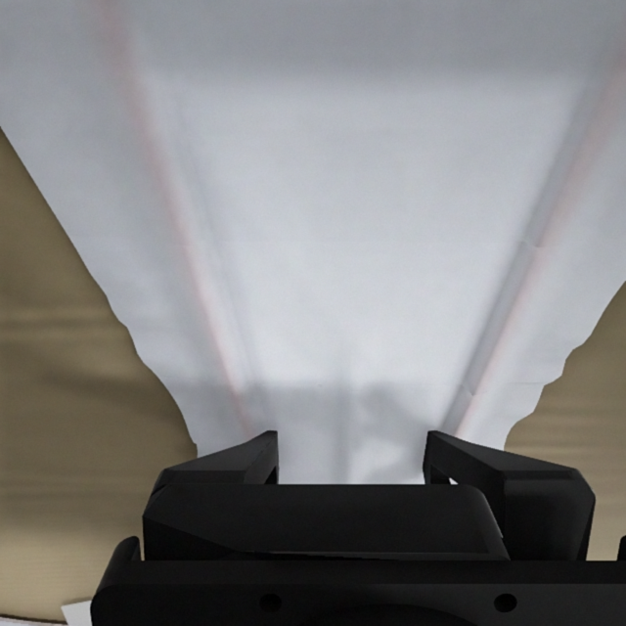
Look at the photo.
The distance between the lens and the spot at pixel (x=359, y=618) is ten centimetres.
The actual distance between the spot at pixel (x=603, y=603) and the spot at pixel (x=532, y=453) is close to eleven centimetres.
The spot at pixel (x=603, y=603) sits eleven centimetres from the camera.
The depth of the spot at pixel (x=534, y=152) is fifteen centimetres.
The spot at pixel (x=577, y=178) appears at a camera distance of fifteen centimetres.
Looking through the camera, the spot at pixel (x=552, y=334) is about eighteen centimetres away.
